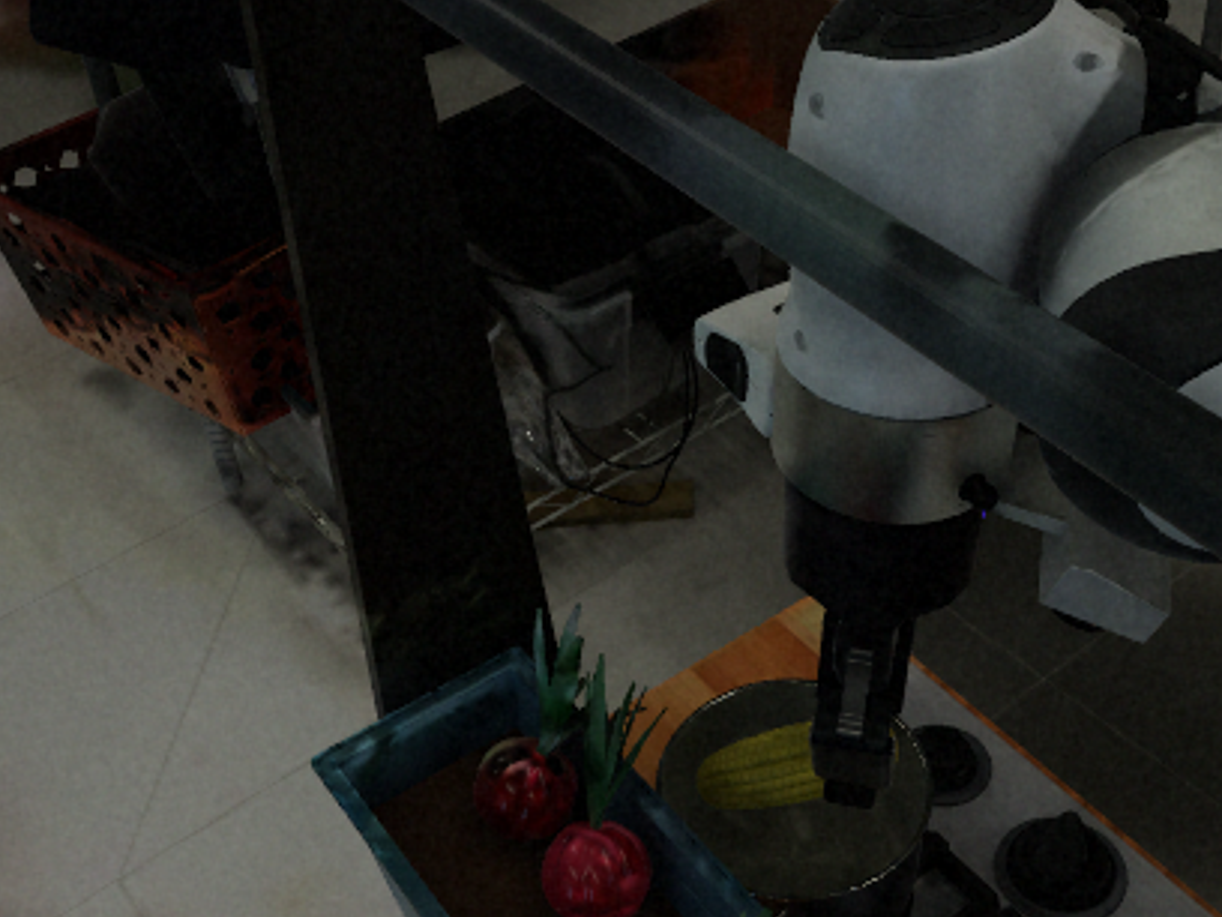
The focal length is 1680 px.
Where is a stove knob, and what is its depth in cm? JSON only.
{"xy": [1079, 858], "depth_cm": 76.6}
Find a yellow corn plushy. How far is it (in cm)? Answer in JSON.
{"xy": [744, 765], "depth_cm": 73.2}
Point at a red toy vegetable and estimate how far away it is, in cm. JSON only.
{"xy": [537, 801], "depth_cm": 65.6}
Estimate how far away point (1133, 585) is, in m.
0.561
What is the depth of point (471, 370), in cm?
63.2
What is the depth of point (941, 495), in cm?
57.7
